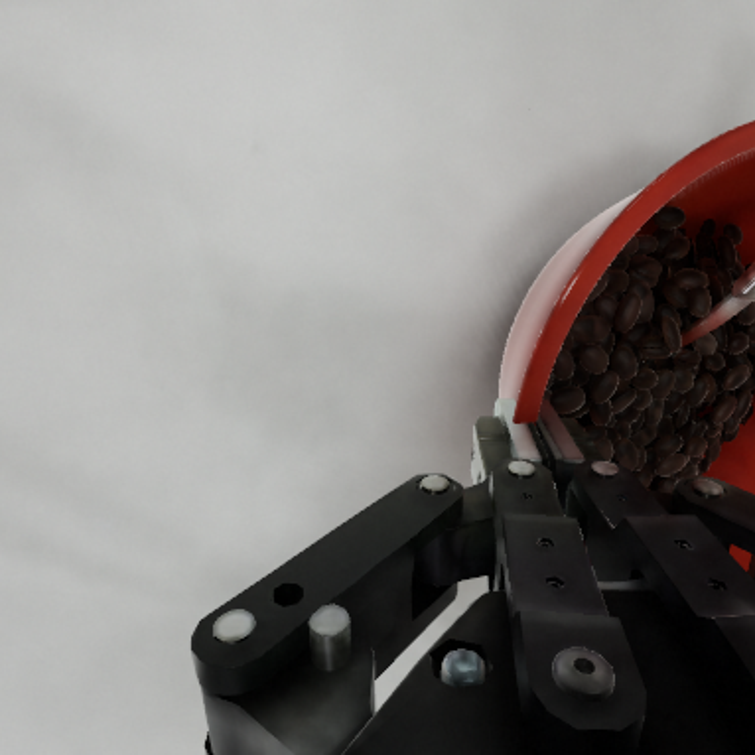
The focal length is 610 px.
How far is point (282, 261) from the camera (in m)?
0.170
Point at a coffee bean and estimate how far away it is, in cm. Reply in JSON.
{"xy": [629, 318], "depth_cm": 18.6}
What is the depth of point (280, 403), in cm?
18.4
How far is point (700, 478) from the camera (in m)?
0.122
